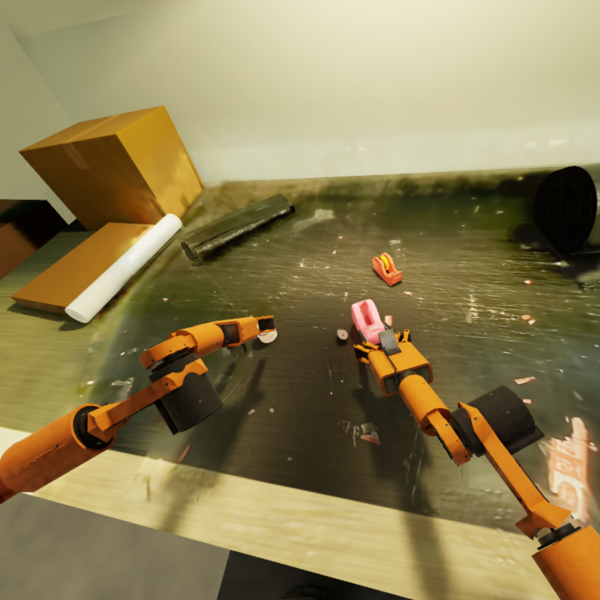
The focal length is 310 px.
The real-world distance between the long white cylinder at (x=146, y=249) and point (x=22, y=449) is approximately 844 millimetres.
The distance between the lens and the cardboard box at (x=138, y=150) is 1124 millimetres.
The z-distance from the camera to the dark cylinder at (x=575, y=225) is 683 millimetres.
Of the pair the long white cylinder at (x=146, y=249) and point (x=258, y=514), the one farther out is the long white cylinder at (x=146, y=249).
